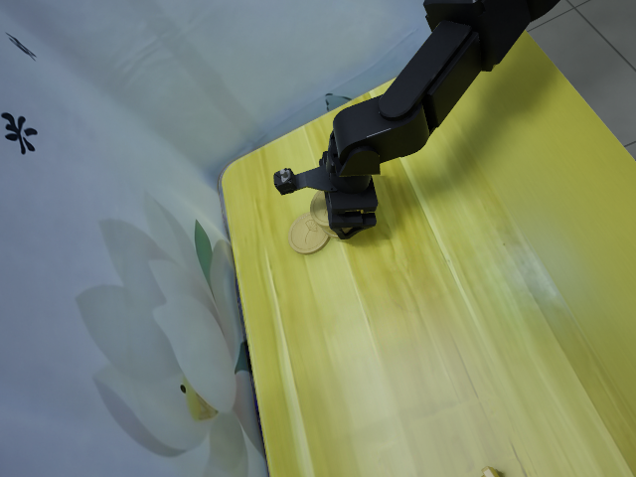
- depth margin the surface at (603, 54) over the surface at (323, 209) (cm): 82.7
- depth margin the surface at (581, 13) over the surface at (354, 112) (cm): 107.3
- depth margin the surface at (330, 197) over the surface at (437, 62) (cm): 9.4
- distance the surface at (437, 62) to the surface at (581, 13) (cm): 147.6
